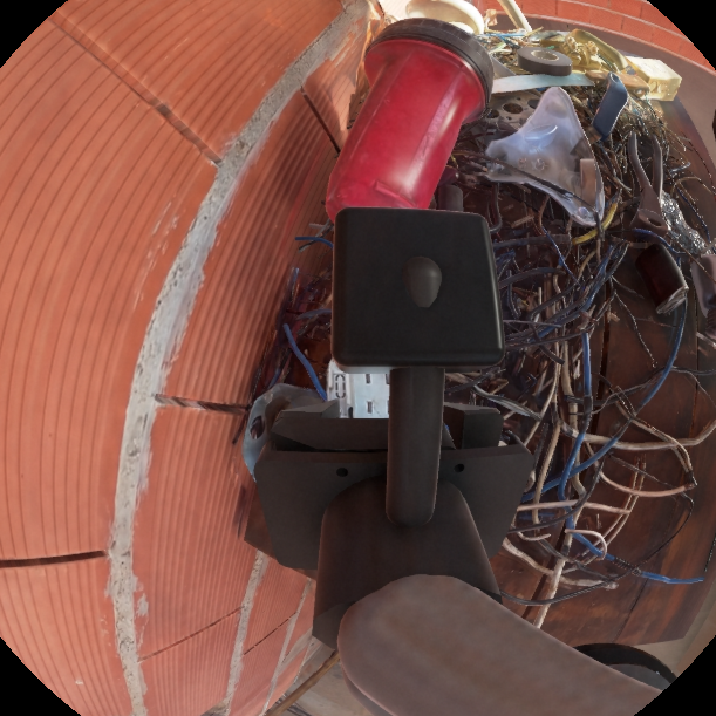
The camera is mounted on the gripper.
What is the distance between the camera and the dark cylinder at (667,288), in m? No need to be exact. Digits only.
0.16
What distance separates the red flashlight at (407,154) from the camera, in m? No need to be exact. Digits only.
0.18
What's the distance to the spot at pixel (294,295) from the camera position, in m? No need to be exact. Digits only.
0.30
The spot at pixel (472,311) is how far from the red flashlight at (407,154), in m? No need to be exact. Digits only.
0.17
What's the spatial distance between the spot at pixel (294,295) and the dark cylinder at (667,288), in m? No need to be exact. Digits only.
0.34
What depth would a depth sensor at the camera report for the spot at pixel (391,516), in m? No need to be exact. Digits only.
0.08
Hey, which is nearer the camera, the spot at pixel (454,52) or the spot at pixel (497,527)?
spot at pixel (497,527)
